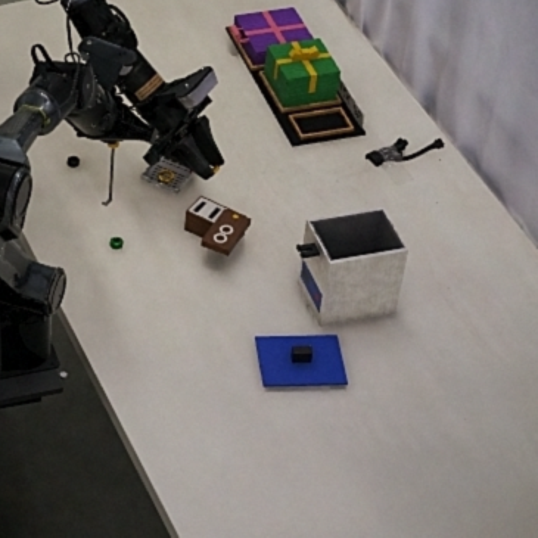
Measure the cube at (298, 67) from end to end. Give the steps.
True size ≈ 10.4 cm
Endpoints: (269, 71), (336, 62)
Apparent size = √((336 - 269)² + (71 - 62)²) = 68 px
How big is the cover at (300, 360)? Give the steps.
True size ≈ 11.2 cm
Endpoints: (259, 361), (343, 359)
Apparent size = √((343 - 259)² + (361 - 359)²) = 84 px
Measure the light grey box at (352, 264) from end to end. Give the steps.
True size ≈ 14.8 cm
Endpoints: (344, 213), (361, 319)
Apparent size = √((361 - 344)² + (319 - 213)²) = 107 px
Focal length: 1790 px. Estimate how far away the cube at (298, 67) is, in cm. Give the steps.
Distance = focal length × true size / apparent size = 1790 × 10.4 / 68 = 273.8 cm
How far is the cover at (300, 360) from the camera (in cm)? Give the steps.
Distance = focal length × true size / apparent size = 1790 × 11.2 / 84 = 238.7 cm
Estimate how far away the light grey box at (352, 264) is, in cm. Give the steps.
Distance = focal length × true size / apparent size = 1790 × 14.8 / 107 = 247.6 cm
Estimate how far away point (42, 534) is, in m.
3.06
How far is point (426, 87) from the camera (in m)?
2.82
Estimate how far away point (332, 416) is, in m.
2.31
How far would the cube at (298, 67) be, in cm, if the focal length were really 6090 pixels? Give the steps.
Distance = focal length × true size / apparent size = 6090 × 10.4 / 68 = 931.4 cm
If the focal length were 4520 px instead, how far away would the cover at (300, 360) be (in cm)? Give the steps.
Distance = focal length × true size / apparent size = 4520 × 11.2 / 84 = 602.7 cm
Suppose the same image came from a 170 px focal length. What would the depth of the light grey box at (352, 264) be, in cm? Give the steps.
Distance = focal length × true size / apparent size = 170 × 14.8 / 107 = 23.5 cm
